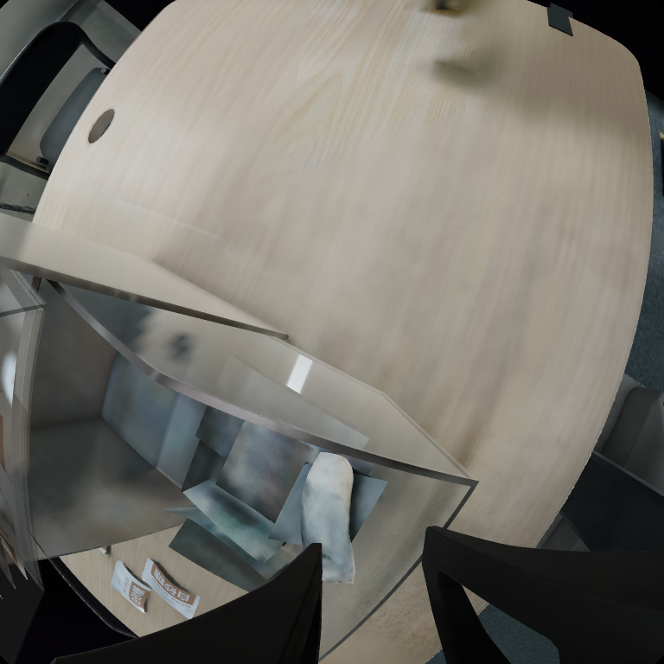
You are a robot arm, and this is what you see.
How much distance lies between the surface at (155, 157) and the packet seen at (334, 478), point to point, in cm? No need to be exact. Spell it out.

twenty-seven centimetres

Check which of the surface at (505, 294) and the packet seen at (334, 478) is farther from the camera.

the surface at (505, 294)

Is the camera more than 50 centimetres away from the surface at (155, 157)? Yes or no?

no

